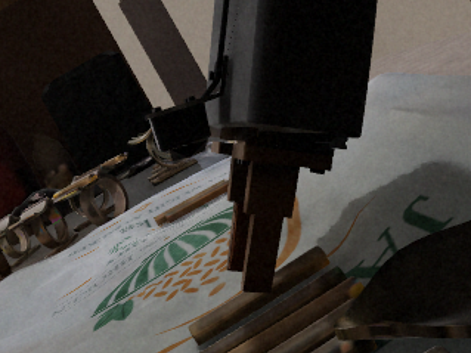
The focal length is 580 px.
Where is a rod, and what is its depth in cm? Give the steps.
Position in the image: (312, 266)
Opposite edges: (193, 336), (324, 254)
Span in the image = √((324 − 193)² + (336 − 254)²) = 155 px
True span ≈ 7.4 cm
Depth = focal length × true span ÷ span in the image = 580 × 7.4 ÷ 155 = 27.7 cm
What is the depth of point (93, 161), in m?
1.660
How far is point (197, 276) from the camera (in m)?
0.355
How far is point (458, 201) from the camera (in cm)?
24.3
